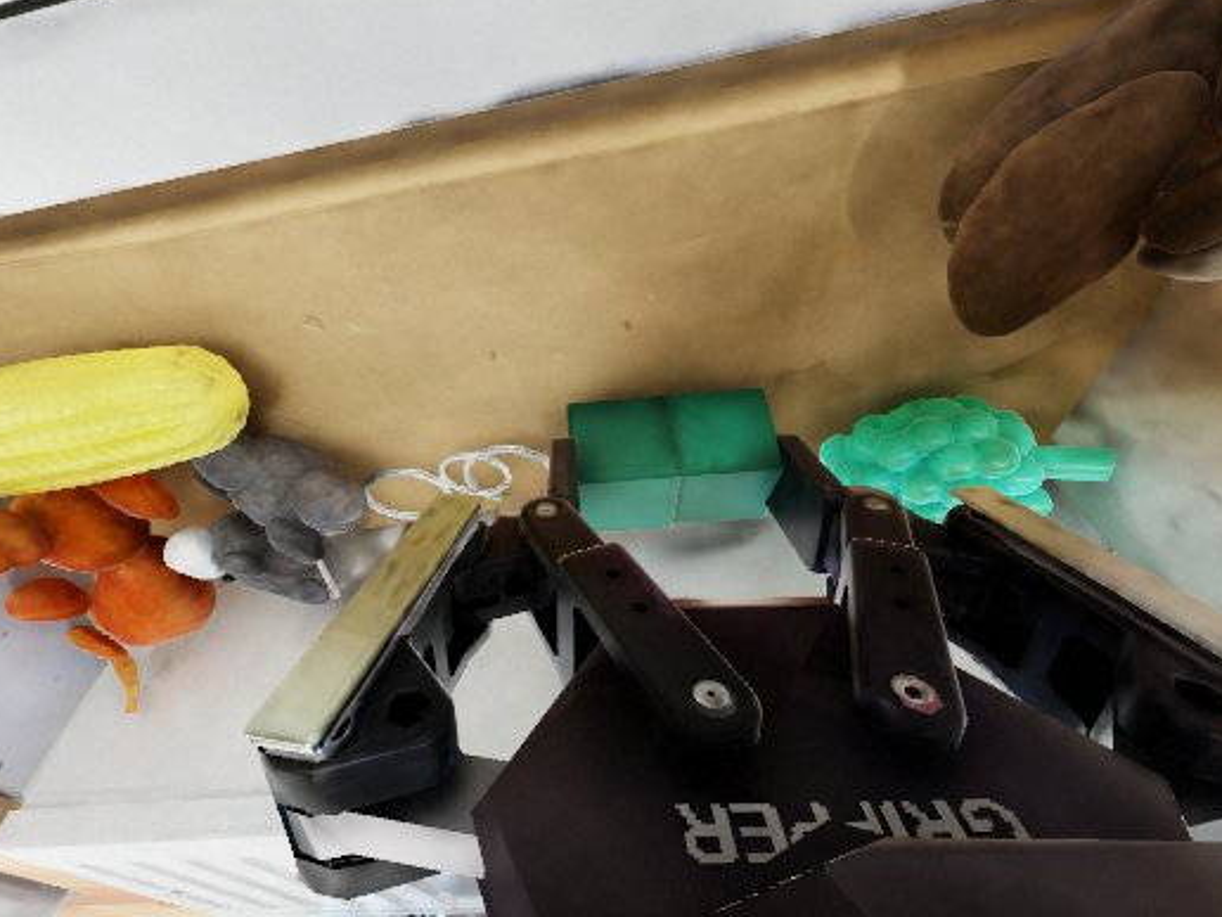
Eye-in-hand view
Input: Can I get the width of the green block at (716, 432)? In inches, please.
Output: Around 1 in, I'd say.
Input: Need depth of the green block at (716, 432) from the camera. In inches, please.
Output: Depth: 6 in.
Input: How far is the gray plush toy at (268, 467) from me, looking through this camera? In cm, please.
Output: About 16 cm.
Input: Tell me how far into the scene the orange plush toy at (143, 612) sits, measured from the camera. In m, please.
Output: Looks like 0.17 m.
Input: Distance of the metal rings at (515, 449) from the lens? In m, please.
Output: Looks like 0.18 m.
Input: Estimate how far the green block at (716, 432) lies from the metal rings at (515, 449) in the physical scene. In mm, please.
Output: Approximately 64 mm.
